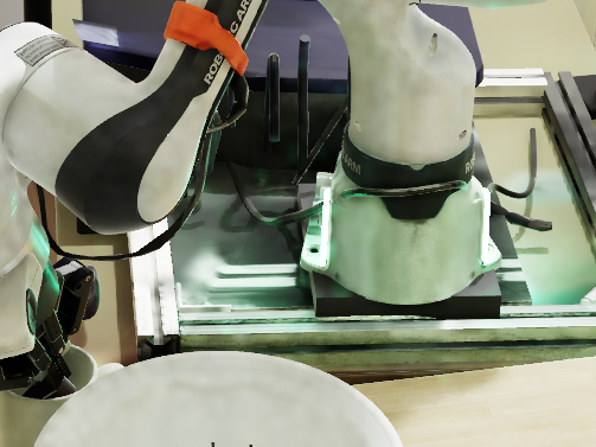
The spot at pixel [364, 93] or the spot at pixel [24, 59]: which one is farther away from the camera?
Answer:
the spot at pixel [364, 93]
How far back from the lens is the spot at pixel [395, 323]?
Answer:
7 ft
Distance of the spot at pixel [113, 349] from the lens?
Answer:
7 ft
